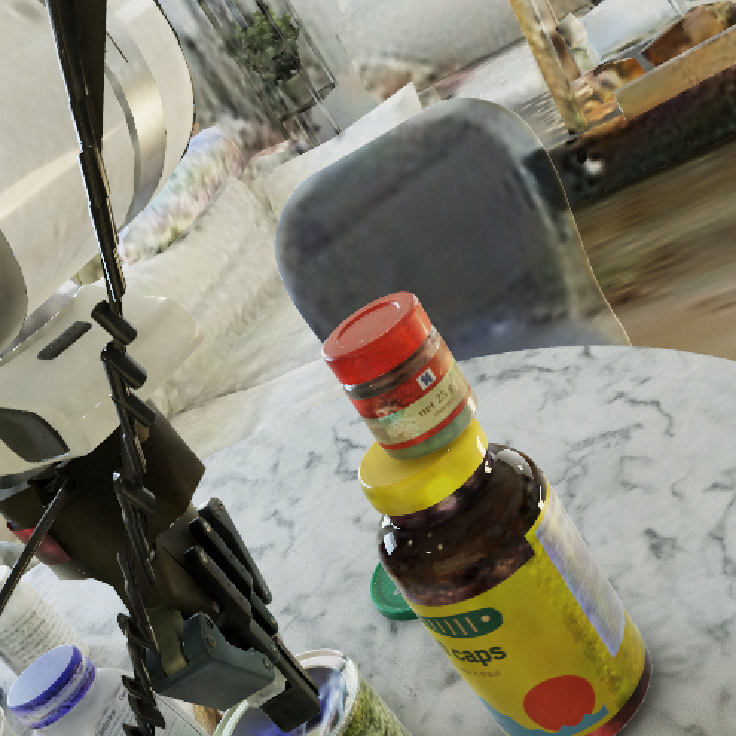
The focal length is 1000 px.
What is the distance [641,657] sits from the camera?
445mm

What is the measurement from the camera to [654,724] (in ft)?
1.42

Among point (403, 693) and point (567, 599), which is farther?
point (403, 693)

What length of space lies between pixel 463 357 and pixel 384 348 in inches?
48.13

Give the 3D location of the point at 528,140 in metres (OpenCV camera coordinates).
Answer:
(0.240, -0.338, 1.493)

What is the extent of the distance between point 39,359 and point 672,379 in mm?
431

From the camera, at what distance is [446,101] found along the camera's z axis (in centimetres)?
151.7

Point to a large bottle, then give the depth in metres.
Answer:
(512, 567), 0.397 metres

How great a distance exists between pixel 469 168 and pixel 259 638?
1192mm

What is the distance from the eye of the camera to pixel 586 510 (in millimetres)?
586

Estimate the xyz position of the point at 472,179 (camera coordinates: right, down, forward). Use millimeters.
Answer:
(160, -289, 1540)

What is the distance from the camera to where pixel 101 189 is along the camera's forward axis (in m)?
0.22

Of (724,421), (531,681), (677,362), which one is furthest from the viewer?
(677,362)

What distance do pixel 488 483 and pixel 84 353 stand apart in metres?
0.17

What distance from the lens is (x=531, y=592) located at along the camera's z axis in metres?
0.40

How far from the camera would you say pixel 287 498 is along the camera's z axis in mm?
820

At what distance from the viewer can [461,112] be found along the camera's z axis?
1.51 metres

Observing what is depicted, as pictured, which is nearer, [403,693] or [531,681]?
[531,681]

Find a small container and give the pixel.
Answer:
(406, 423)
